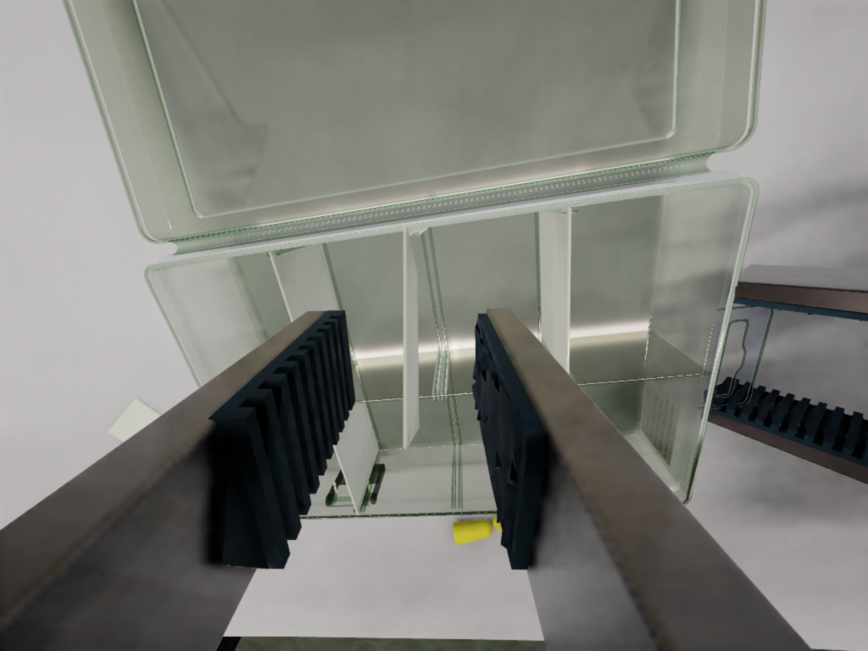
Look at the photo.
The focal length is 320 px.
Of the two candidates, the surface at x=742, y=296 and the yellow foam earplug at pixel x=480, y=529, the one nearest the TCP is the surface at x=742, y=296.
Horizontally, the surface at x=820, y=427 is offset from the gripper to the right.
Distance from the claw tips to the surface at x=775, y=403 is estimated at 147mm.
The gripper's remaining advance to be level with the surface at x=820, y=427 is 23mm.
On the wrist cam picture, the surface at x=820, y=427 is away from where the fingers aim, vertically, by 37mm down.
